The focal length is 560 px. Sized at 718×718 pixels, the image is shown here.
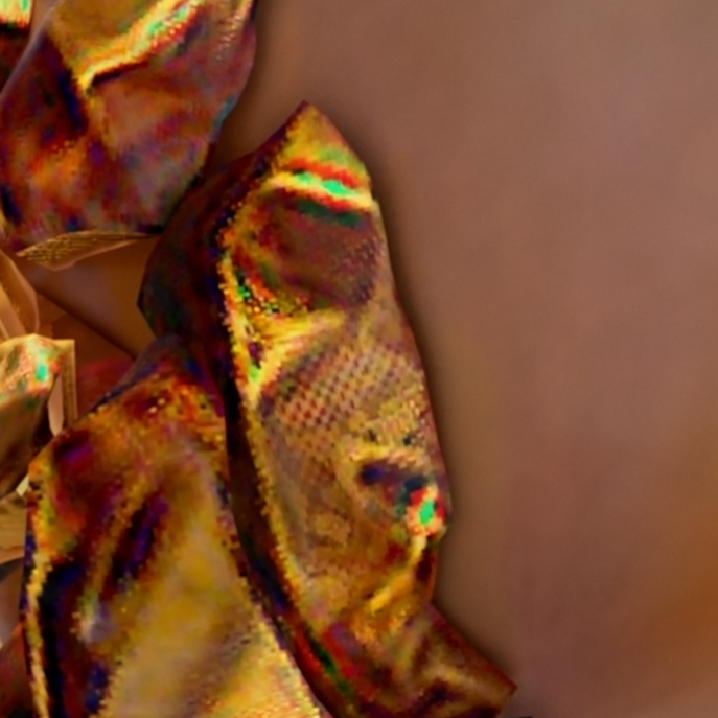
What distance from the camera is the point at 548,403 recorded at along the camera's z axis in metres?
0.07

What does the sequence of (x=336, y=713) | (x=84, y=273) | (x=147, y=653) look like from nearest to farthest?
1. (x=147, y=653)
2. (x=336, y=713)
3. (x=84, y=273)

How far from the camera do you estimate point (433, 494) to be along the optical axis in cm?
8.3

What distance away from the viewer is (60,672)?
0.163ft

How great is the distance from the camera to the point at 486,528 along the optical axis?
0.08 meters

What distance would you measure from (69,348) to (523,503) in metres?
0.07

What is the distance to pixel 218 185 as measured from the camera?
7.8 cm

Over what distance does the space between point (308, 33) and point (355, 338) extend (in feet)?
0.19

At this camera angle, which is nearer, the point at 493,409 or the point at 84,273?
the point at 493,409

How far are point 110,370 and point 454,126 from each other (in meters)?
0.09

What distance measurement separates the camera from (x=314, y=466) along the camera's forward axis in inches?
2.98

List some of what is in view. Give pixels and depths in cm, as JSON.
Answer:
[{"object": "crumpled gold foil", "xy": [197, 717], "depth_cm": 5.7}]

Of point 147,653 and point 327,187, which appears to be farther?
point 327,187

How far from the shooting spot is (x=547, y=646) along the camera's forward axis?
0.08m

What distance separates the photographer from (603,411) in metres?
0.07

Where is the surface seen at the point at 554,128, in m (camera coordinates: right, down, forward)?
(0.027, -0.033, 0.071)

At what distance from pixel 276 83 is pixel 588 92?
0.06m

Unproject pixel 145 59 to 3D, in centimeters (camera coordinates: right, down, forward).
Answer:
(-3.6, -5.6, 8.7)
